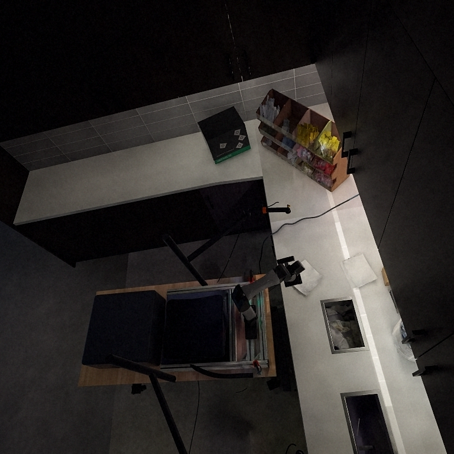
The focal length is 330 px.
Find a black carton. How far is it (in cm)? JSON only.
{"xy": [219, 135], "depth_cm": 238.4}
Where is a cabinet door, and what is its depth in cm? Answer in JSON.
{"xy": [386, 144], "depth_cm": 102.8}
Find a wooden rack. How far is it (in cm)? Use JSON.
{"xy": [301, 133], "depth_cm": 210.2}
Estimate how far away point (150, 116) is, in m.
2.65
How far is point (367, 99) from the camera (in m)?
1.13
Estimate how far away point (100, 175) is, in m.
2.84
